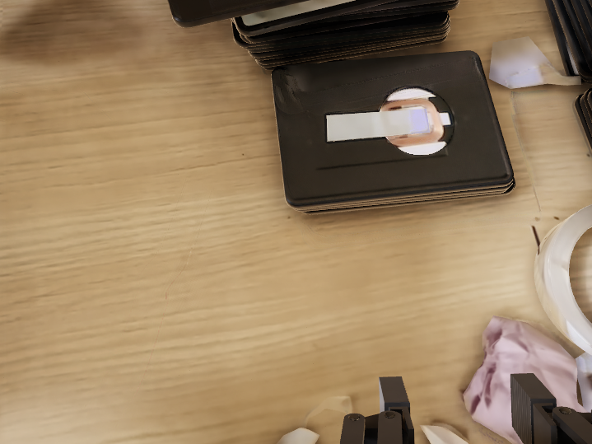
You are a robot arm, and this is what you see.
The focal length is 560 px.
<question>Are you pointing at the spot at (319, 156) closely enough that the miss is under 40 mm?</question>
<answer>nope</answer>
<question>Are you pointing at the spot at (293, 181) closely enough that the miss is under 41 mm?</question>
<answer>nope</answer>
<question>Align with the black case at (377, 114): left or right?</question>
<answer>left</answer>
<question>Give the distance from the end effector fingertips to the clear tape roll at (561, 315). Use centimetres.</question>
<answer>about 18.3 cm</answer>
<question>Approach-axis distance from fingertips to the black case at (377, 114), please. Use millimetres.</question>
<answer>about 191 mm</answer>
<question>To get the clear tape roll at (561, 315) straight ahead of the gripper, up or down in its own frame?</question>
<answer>down</answer>
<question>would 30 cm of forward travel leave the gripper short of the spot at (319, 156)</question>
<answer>nope</answer>
